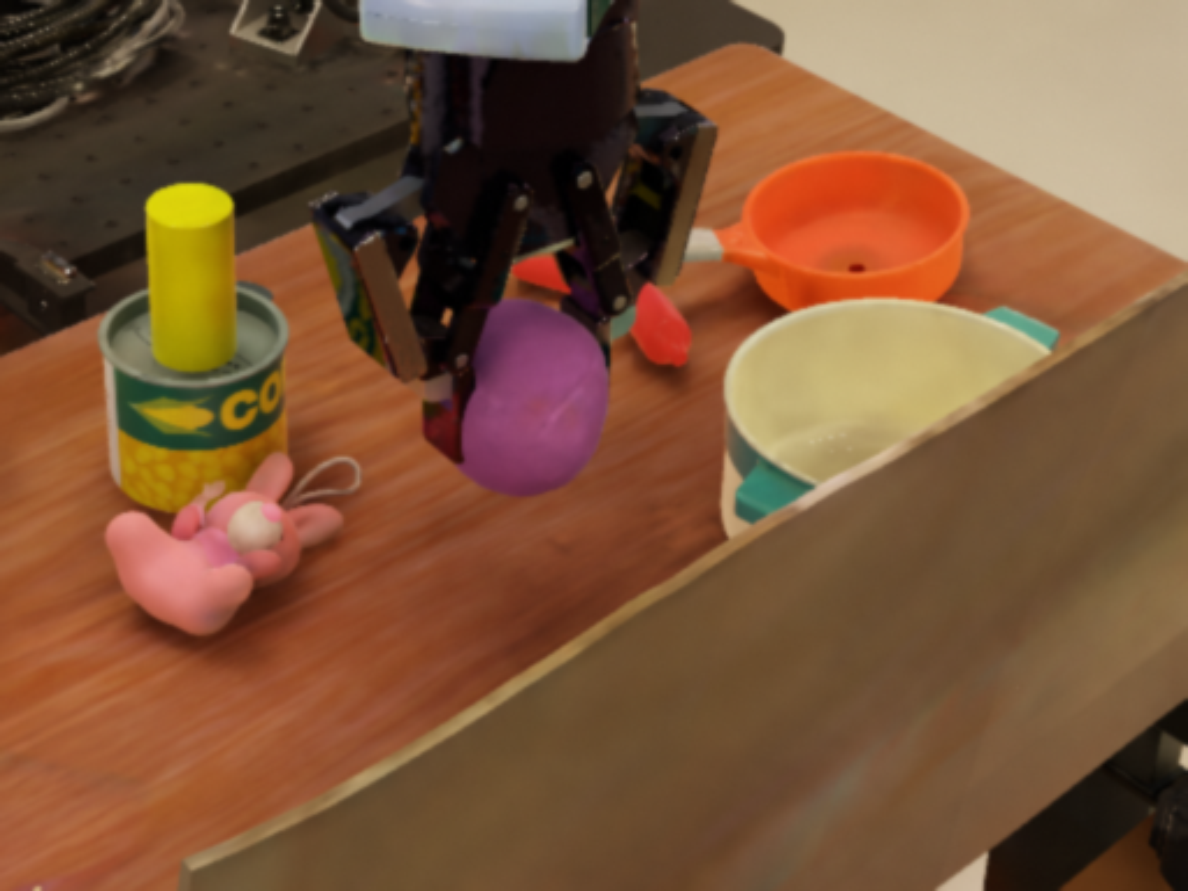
[INFO] the purple rounded toy located at <562, 418> depth value: 95.9 cm
[INFO] the yellow block depth (from camera): 100.6 cm
[INFO] the yellow block width across: 2.9 cm
